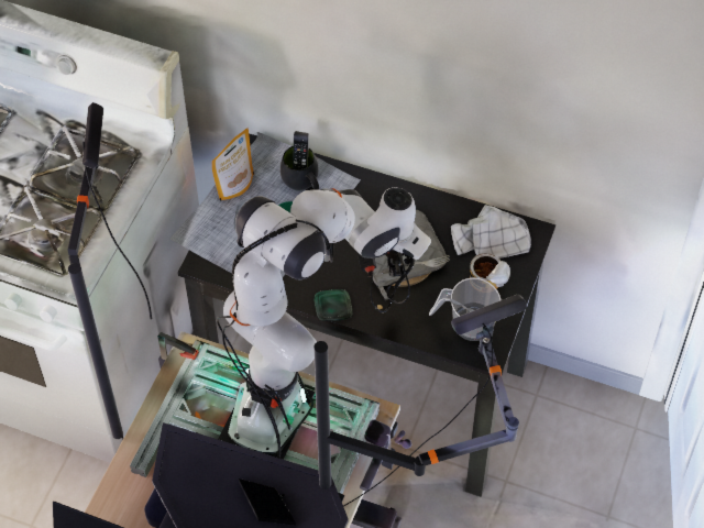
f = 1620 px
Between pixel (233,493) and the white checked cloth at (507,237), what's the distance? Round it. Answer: Around 1.1 metres.
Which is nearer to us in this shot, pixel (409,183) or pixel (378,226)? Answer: That would be pixel (378,226).
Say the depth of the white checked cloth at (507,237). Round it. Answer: The white checked cloth at (507,237) sits about 4.3 metres away.
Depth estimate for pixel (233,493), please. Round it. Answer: Looks like 3.8 metres.
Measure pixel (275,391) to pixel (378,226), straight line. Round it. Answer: Estimated: 0.5 metres.
